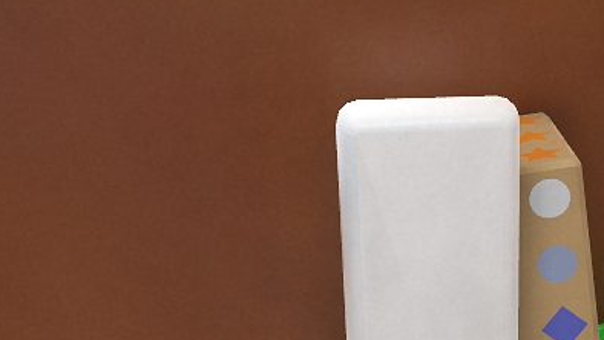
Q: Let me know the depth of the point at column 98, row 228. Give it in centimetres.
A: Maybe 30.5 centimetres.
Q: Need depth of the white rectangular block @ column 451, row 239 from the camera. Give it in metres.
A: The camera is 0.228 metres from the white rectangular block @ column 451, row 239.
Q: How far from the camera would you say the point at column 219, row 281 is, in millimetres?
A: 307 millimetres.
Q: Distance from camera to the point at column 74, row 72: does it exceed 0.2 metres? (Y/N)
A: Y
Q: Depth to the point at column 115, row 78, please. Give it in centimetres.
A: I'd say 29.2 centimetres.
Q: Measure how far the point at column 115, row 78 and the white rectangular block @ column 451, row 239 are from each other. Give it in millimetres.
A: Roughly 117 millimetres.
